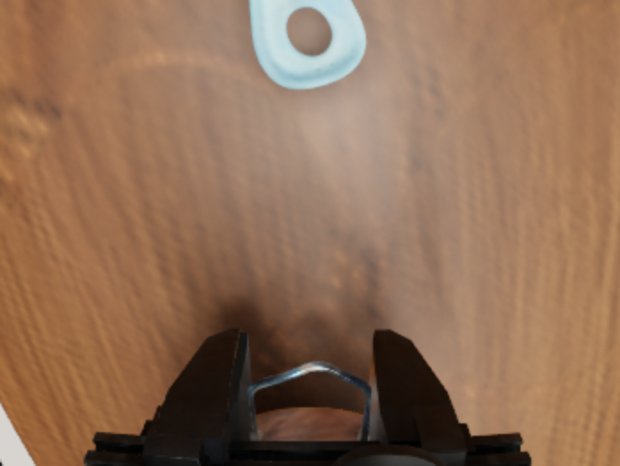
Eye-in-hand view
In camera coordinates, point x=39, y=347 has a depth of 18 centimeters.
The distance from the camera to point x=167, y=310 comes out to 17 centimeters.
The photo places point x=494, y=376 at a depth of 18 centimeters.
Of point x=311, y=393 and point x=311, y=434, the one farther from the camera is point x=311, y=393.
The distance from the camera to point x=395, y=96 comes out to 15 centimeters.
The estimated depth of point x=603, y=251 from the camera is 17 centimeters.
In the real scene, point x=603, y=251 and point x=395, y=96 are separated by 9 centimeters, point to point.
